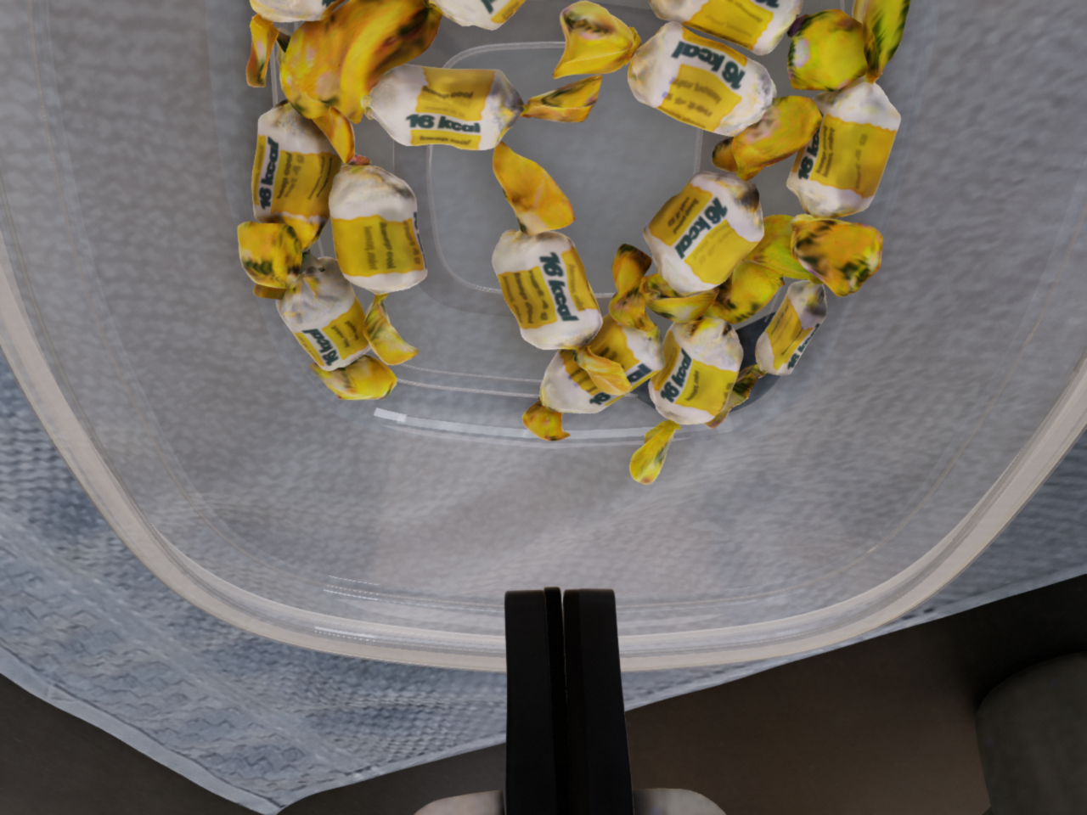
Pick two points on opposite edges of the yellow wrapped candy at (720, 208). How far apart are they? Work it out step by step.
Actual size ~ 5.1 cm
Endpoints: (646, 307), (805, 97)
Size in the image = sqrt((805 - 646)**2 + (307 - 97)**2) = 263 px
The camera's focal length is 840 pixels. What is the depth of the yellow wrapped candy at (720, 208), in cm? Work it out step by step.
Depth = focal length * actual size / size in the image = 840 * 5.1 / 263 = 16.3 cm
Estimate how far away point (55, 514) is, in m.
0.23
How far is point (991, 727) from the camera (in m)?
0.29
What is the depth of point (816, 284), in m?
0.17
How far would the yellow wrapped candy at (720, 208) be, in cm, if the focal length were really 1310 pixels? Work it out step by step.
Depth = focal length * actual size / size in the image = 1310 * 5.1 / 263 = 25.4 cm
